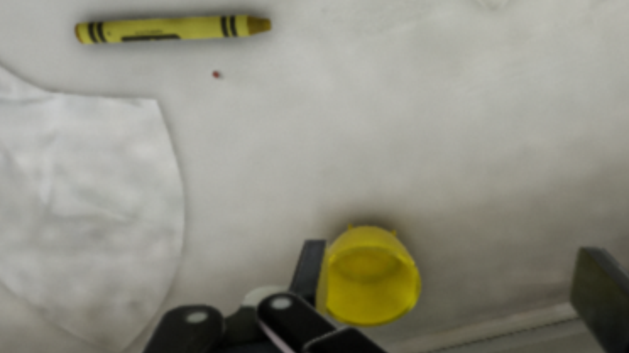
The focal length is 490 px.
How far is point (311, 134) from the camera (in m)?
0.259
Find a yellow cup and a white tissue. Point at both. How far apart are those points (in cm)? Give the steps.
Yellow cup: at (379, 287), depth ≈ 30.6 cm
White tissue: at (68, 250), depth ≈ 29.1 cm
Difference in the image plane ≈ 18.8 cm
Depth difference = 30.6 - 29.1 = 1.5 cm
Total distance = √(difference in the image plane² + depth difference²) = √(18.8² + 1.5²) = 18.9 cm
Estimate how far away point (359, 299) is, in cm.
30.1
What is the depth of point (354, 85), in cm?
24.6
